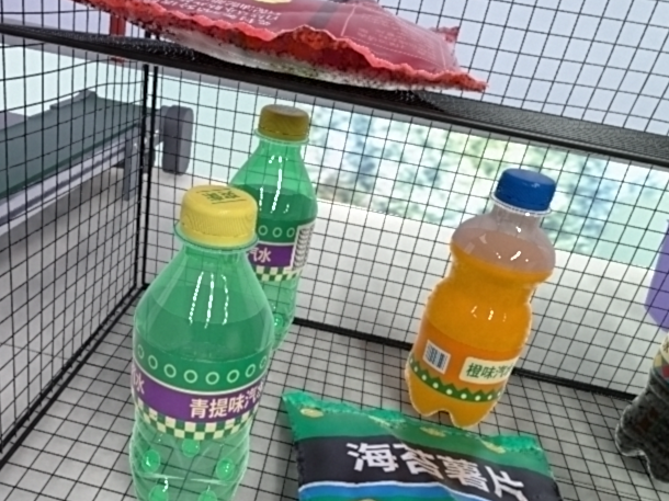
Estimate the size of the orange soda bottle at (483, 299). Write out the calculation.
Actual size ≈ 12.5 cm
Edges: (442, 409), (519, 208)
Apparent size = √((519 - 442)² + (409 - 208)²) = 215 px
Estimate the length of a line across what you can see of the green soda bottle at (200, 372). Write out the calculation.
Actual size ≈ 5.4 cm
Edges: (132, 364), (264, 381)
Apparent size = √((264 - 132)² + (381 - 364)²) = 133 px
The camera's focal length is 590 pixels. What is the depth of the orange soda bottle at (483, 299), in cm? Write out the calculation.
Depth = focal length × actual size / apparent size = 590 × 12.5 / 215 = 34.3 cm
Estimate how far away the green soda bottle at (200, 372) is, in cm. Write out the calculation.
Depth = focal length × actual size / apparent size = 590 × 5.4 / 133 = 24.0 cm
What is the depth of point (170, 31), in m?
0.197
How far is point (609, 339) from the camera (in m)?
0.507
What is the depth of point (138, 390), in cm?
24.4
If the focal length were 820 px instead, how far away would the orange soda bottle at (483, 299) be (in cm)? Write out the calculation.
Depth = focal length × actual size / apparent size = 820 × 12.5 / 215 = 47.7 cm
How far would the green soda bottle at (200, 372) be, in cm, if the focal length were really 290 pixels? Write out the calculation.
Depth = focal length × actual size / apparent size = 290 × 5.4 / 133 = 11.8 cm
